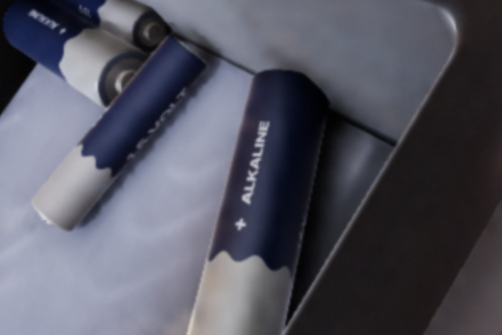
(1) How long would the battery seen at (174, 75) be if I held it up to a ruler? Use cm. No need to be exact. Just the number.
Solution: 4
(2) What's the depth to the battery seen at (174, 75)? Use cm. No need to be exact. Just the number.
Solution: 17
